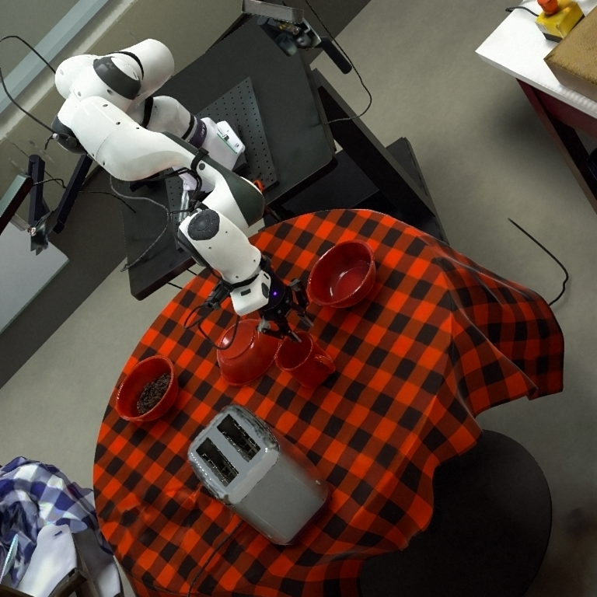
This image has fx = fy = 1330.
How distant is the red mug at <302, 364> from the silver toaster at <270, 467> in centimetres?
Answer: 31 centimeters
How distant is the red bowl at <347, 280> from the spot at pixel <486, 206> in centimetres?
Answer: 113 centimeters
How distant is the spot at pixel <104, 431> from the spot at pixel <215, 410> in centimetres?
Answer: 33 centimeters
